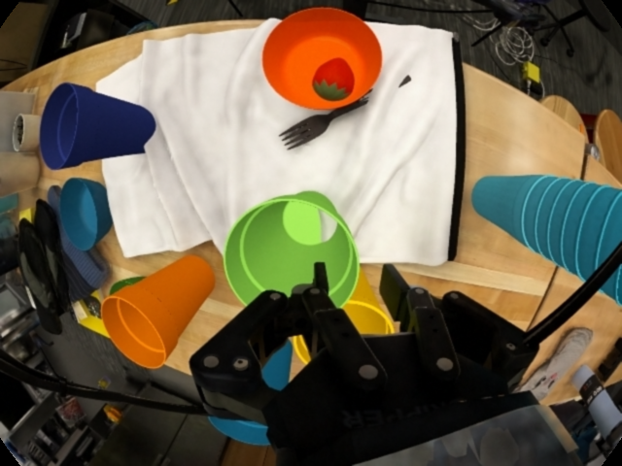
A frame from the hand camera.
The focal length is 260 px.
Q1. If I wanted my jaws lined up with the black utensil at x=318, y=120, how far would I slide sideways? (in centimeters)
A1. 1.8 cm left

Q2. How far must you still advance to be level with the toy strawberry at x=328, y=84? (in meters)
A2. approx. 0.102 m

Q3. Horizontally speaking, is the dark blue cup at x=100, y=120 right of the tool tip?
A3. nope

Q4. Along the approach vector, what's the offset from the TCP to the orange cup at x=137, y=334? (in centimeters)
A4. approx. 4.5 cm

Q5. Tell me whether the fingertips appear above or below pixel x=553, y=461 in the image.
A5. above

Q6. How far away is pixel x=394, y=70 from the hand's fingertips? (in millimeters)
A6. approx. 229 mm

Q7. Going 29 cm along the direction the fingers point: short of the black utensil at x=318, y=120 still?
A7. nope

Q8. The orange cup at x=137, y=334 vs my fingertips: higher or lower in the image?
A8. lower

